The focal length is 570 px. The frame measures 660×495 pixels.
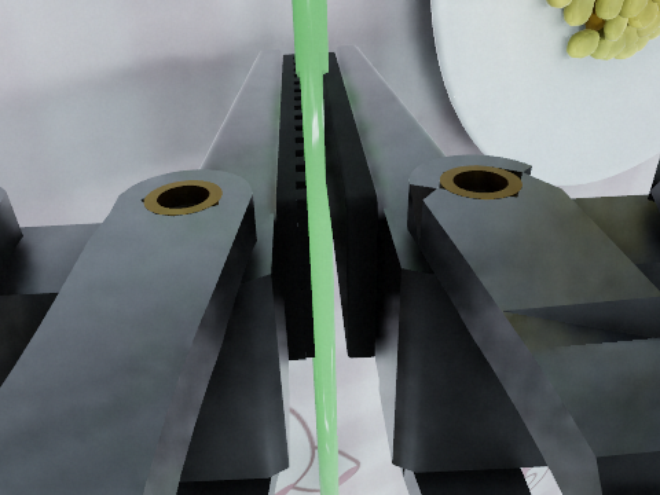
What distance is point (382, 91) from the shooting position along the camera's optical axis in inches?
3.17

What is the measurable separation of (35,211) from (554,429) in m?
0.12

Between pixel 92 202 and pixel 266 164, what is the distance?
0.08 metres

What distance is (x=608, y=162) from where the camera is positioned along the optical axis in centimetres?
18.8

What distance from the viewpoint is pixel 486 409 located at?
0.161 feet

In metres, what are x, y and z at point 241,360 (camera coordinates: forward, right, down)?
(0.045, -0.007, 0.009)

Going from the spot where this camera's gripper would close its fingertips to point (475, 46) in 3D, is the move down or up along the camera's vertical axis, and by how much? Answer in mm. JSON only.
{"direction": "up", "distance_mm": 21}

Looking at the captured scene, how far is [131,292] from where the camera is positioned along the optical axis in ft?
0.11

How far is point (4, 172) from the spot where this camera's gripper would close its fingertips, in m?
0.06

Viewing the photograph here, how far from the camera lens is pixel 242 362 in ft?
0.15

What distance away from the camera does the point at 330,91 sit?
85 mm

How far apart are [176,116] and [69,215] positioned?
0.03 meters

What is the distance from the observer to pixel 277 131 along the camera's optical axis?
0.230 ft

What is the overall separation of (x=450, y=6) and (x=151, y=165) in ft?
0.25

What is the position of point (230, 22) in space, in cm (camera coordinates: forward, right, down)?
(11.9, -2.1, -4.7)

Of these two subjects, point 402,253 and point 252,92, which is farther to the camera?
point 252,92

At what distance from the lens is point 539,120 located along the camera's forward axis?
16.8 cm

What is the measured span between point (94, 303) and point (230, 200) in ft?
0.05

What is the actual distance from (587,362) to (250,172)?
39 mm

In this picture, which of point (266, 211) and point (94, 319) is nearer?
point (94, 319)

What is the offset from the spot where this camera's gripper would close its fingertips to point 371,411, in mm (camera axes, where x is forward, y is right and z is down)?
(115, 20, 92)

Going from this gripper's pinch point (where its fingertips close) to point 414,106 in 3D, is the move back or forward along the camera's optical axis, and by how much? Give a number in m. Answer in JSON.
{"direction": "forward", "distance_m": 0.045}

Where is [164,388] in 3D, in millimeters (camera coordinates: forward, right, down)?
(26, -8, 6)

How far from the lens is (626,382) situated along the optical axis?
0.03 metres

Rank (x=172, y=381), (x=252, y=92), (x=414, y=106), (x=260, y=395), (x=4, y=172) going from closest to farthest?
(x=172, y=381), (x=260, y=395), (x=252, y=92), (x=4, y=172), (x=414, y=106)

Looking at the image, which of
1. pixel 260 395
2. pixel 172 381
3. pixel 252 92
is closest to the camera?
pixel 172 381

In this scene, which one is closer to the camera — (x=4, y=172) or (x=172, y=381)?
(x=172, y=381)
